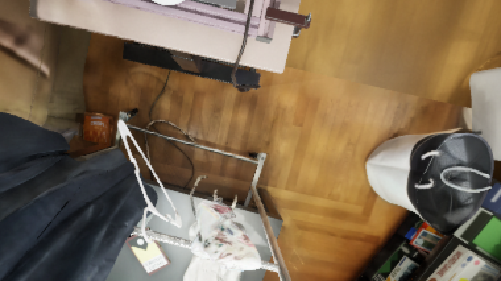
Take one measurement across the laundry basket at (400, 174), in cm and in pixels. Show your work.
Real size ≈ 40.9 cm
Edges: (408, 209), (454, 133)
Apparent size = sqrt((454 - 408)^2 + (209 - 133)^2) = 89 px
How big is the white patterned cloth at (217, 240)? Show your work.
Real size ≈ 19.7 cm
Edges: (197, 207), (236, 270)
Apparent size = sqrt((236 - 197)^2 + (270 - 207)^2) = 74 px
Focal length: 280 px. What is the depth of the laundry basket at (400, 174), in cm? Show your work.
Distance from the camera = focal length * real size / apparent size = 280 * 40.9 / 89 = 128.7 cm
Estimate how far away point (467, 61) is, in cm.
141.3
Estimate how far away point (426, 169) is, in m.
1.110
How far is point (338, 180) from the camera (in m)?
1.538
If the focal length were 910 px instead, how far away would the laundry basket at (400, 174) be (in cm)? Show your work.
Distance from the camera = focal length * real size / apparent size = 910 * 40.9 / 89 = 418.2 cm
